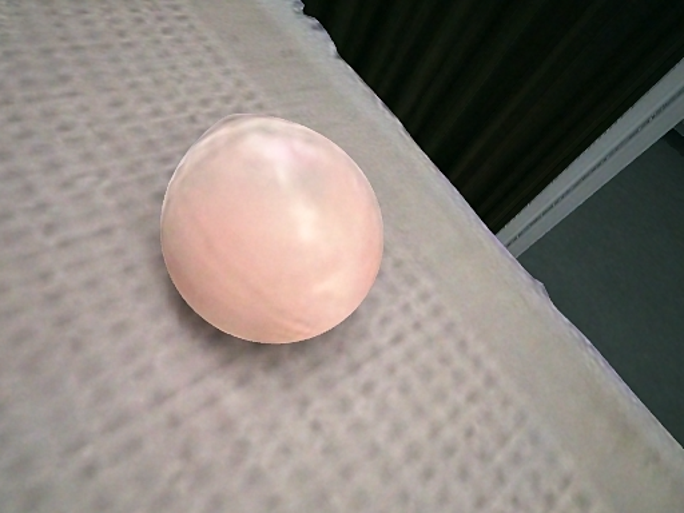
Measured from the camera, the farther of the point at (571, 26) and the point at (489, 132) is the point at (489, 132).
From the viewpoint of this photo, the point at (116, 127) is 6.8 inches away.
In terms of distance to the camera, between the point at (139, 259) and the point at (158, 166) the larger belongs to the point at (158, 166).
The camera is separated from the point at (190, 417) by 5.0 inches.
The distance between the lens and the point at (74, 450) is 4.5 inches.
